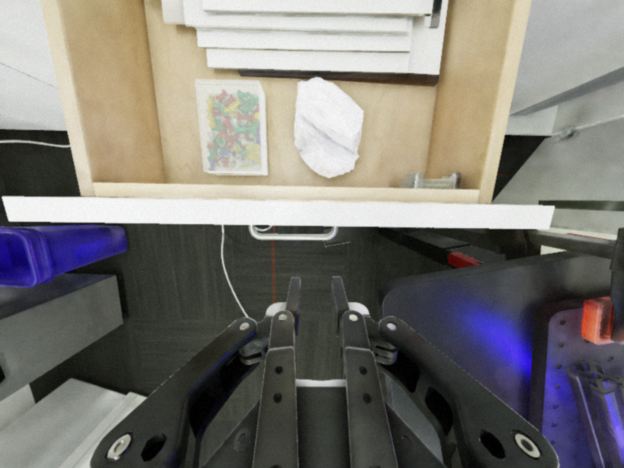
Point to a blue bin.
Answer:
[78, 249]

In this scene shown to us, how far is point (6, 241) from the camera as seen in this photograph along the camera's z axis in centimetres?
69.1

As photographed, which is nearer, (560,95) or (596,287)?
(596,287)

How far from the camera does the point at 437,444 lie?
217 mm

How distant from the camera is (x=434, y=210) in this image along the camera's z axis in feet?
0.463

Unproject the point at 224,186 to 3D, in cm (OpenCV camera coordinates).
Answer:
(-7.6, -4.1, 15.7)

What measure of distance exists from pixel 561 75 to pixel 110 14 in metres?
0.766

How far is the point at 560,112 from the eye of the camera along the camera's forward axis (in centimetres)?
74.5

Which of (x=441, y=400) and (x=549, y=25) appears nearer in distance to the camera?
(x=441, y=400)

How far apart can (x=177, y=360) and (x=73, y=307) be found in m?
0.600

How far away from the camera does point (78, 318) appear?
802 millimetres

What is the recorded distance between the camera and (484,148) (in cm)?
15.6

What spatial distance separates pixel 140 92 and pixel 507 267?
424mm

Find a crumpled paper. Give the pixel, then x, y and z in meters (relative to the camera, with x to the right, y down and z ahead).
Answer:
(340,127), at (0.028, -0.106, 0.181)

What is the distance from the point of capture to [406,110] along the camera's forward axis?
0.222m

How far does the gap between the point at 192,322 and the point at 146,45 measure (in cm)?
124.4

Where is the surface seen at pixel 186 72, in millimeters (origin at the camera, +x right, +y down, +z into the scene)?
(-148, -190, 213)

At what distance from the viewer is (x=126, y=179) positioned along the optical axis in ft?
0.606

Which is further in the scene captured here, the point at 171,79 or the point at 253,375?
the point at 253,375
